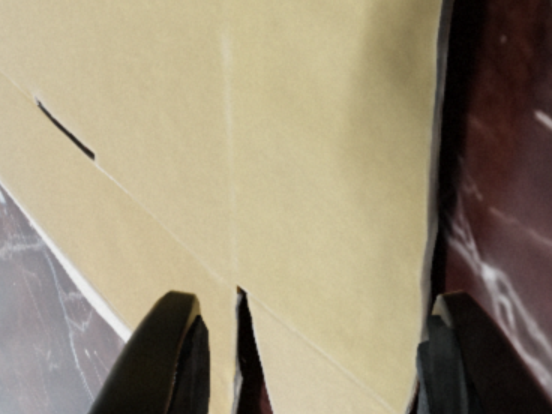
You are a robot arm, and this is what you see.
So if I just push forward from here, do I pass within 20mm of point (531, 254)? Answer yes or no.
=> No.
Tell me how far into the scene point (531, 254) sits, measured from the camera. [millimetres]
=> ~138mm.
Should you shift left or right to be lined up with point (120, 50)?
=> Left.
